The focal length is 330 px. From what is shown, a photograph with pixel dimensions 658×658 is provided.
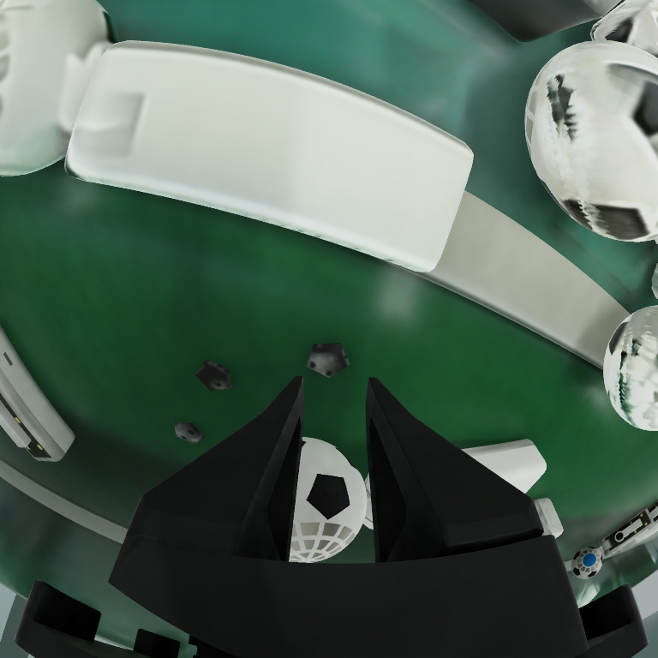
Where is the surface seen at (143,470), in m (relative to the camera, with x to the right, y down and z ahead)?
(-0.134, 0.102, 0.193)

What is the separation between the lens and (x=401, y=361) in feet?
0.459

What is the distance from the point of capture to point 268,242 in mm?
113

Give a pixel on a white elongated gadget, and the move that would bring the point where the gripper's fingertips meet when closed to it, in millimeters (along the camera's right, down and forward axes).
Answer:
(632,528), offset (533, 329, 196)

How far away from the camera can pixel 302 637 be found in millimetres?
29

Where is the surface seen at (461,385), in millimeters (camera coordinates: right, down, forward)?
(64, 27, 148)

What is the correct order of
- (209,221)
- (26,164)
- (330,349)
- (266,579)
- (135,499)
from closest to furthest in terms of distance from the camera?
(266,579) < (26,164) < (209,221) < (330,349) < (135,499)

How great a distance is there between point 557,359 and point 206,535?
172 mm

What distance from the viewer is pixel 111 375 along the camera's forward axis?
0.147 metres

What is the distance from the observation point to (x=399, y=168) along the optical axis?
0.237 ft

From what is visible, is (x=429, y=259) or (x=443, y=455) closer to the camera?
(x=443, y=455)

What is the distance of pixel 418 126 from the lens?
2.72 inches

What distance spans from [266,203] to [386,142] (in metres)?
0.033

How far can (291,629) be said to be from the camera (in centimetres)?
2.9

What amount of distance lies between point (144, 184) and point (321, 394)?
115 mm

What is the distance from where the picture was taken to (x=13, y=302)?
123 mm

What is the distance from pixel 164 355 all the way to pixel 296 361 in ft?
0.207

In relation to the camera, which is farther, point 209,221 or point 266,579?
point 209,221
